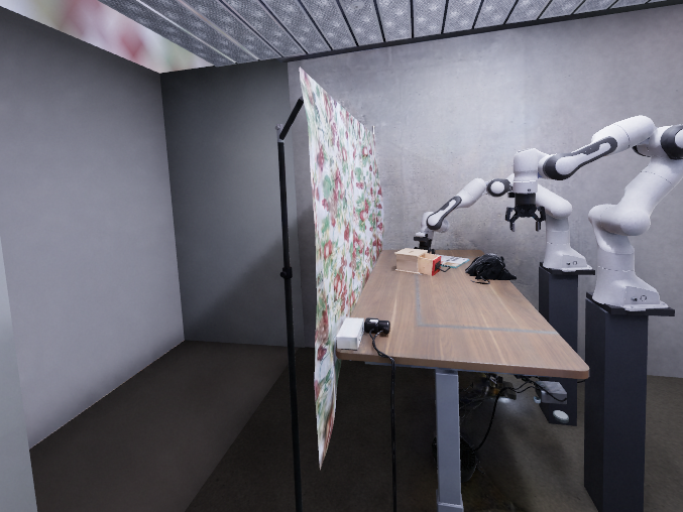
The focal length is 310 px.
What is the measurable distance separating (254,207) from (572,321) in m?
2.347

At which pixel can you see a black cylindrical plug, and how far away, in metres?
(372,326), 1.145 metres

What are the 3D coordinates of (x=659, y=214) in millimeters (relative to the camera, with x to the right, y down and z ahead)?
(2097, -300, 1927)

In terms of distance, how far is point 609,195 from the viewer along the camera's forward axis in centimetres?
196.6

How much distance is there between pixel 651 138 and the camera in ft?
3.417

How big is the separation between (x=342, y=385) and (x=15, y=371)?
1818 mm

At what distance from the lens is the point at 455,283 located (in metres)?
1.605

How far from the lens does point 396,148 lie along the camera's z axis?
2.232m

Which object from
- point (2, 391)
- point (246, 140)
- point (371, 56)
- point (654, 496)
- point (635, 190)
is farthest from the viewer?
point (246, 140)

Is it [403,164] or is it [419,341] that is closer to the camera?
[419,341]

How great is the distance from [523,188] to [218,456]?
2020 mm

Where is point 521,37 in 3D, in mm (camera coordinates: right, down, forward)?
(1238, -1510, 1825)

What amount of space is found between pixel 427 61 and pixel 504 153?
876 mm

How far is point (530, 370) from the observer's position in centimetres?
92.2

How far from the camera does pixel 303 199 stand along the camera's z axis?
2528 mm

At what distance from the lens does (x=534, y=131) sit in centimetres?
197.1

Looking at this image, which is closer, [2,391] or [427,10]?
[2,391]

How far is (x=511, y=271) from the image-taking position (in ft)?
7.408
